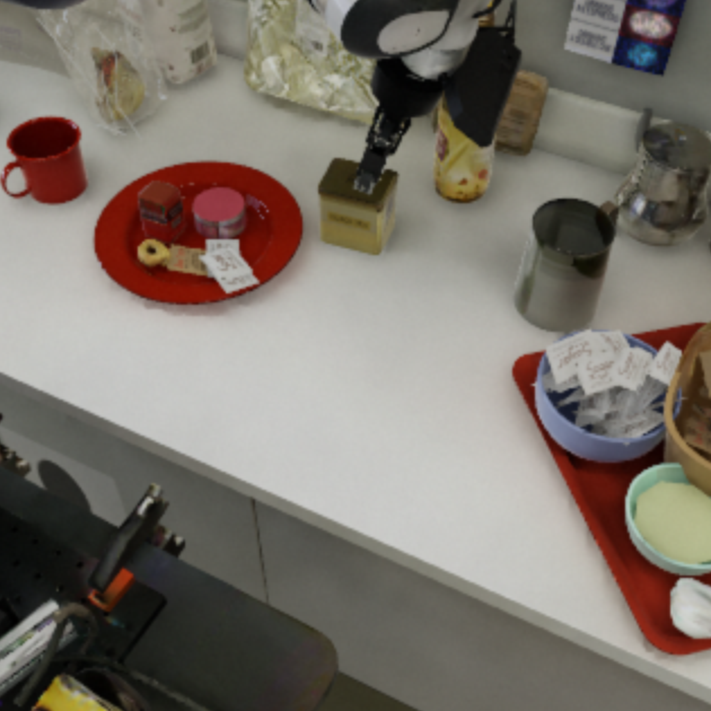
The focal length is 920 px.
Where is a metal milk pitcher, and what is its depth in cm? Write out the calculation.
Pixel: (574, 233)
Edge pixels: (548, 331), (580, 198)
Apparent size = sqrt((580 - 548)^2 + (331 - 198)^2) = 137 px
Actual size: about 15.6 cm
Depth = focal length * actual size / apparent size = 920 * 15.6 / 137 = 104.8 cm
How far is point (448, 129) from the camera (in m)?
1.14
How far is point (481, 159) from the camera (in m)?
1.17
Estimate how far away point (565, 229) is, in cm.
107.7
